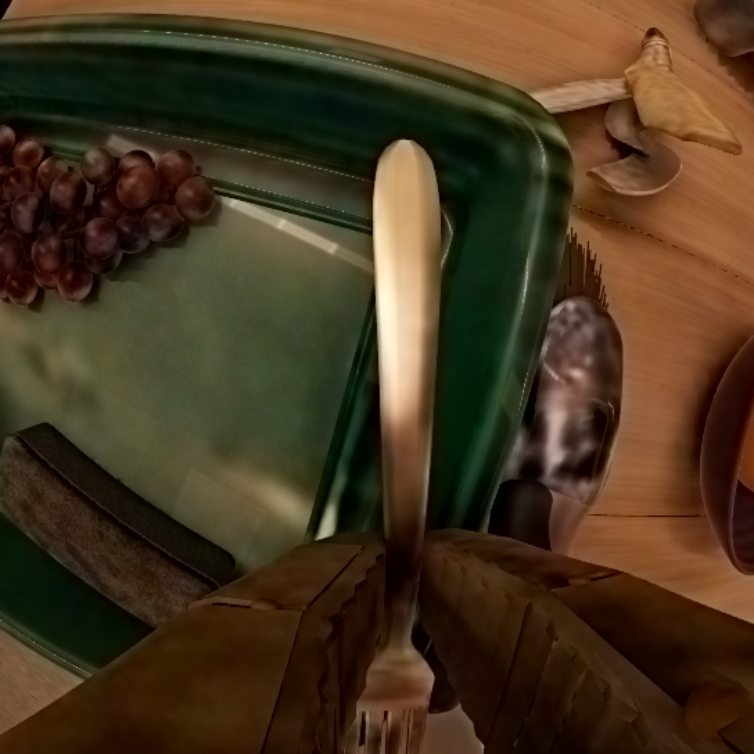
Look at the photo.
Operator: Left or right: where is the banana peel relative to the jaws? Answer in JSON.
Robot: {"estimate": "right"}
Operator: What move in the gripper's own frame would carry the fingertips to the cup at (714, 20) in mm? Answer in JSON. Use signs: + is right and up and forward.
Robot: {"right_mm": 252, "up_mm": 265, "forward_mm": 81}
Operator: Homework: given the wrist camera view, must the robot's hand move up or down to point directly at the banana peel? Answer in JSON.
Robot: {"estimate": "up"}
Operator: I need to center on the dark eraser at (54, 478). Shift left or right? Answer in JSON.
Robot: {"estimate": "left"}
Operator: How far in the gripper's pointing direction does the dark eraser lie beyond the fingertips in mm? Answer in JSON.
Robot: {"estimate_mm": 64}
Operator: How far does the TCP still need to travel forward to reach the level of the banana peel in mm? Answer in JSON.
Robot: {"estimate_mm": 28}
